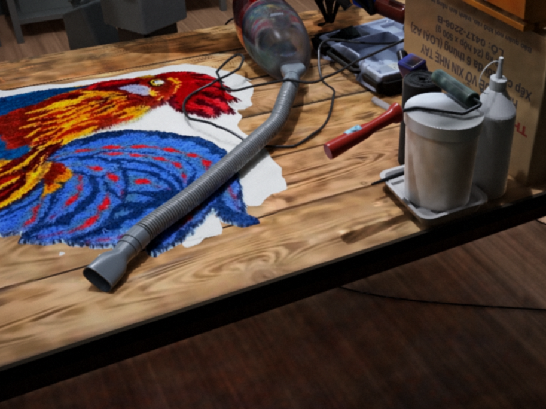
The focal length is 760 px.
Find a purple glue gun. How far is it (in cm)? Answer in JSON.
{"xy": [418, 63], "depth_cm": 129.9}
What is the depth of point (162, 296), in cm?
105.1
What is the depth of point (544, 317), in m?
2.102
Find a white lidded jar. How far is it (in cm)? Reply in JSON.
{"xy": [442, 178], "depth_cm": 117.2}
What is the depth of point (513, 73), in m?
1.249
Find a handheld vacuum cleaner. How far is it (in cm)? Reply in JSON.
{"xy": [105, 272], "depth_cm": 105.0}
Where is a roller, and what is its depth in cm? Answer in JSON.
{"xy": [471, 95], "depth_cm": 116.2}
